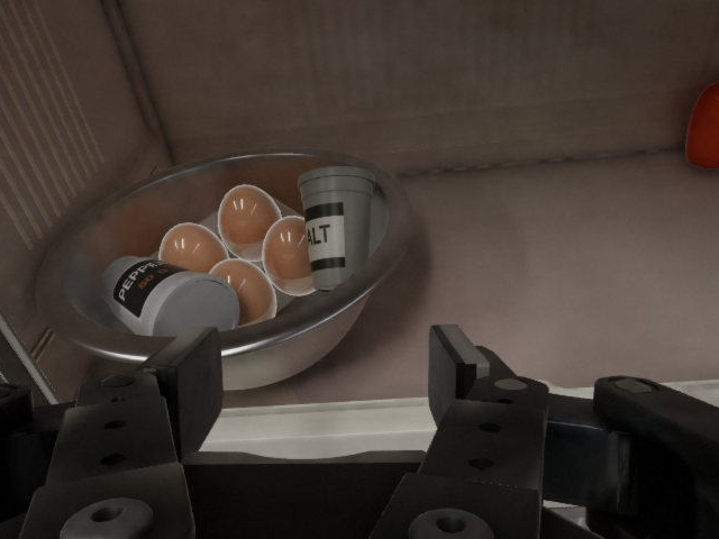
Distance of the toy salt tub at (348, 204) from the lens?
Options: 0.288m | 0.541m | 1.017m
0.288m
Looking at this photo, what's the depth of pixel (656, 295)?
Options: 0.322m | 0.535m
0.322m
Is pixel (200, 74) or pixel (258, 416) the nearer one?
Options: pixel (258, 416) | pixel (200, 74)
pixel (258, 416)
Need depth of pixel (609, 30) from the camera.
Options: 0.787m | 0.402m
0.402m
